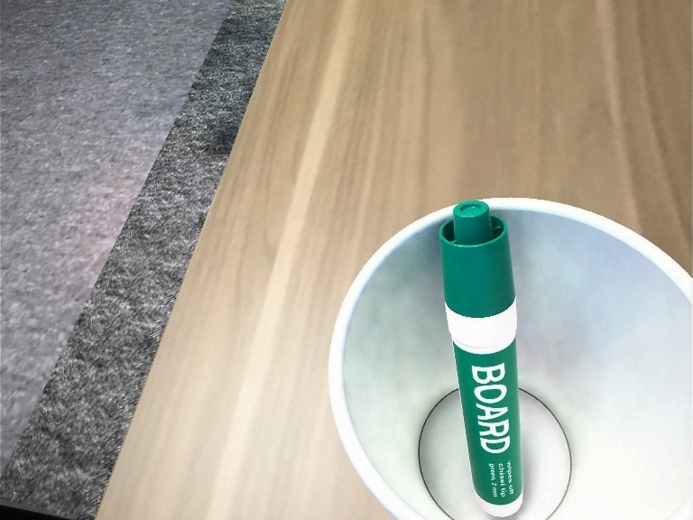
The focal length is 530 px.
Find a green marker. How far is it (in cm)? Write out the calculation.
Location: (496, 449)
Edges: (462, 410), (519, 406)
Apparent size = √((519 − 462)² + (410 − 406)²) = 57 px
Real size ≈ 1.7 cm
Depth = focal length × real size / apparent size = 530 × 1.7 / 57 = 15.8 cm
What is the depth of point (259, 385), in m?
0.245
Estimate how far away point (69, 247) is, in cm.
134.9
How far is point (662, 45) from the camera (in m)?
0.316
